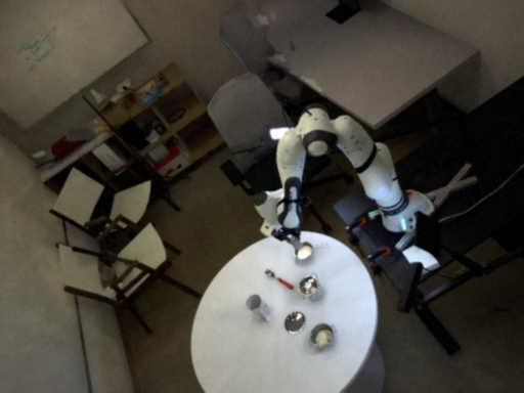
Quick one: is the shallow silver pot @ <320, 335> under 0.046 m wide?
[A] No [B] Yes
A

How much distance separates the camera from the silver lid @ <298, 320>?
[A] 4.4 m [B] 6.3 m [C] 2.2 m [D] 3.1 m
C

Of the two, the armchair @ <131, 206> and the shallow silver pot @ <320, 335>, which is closest to the camera?
[A] the shallow silver pot [B] the armchair
A

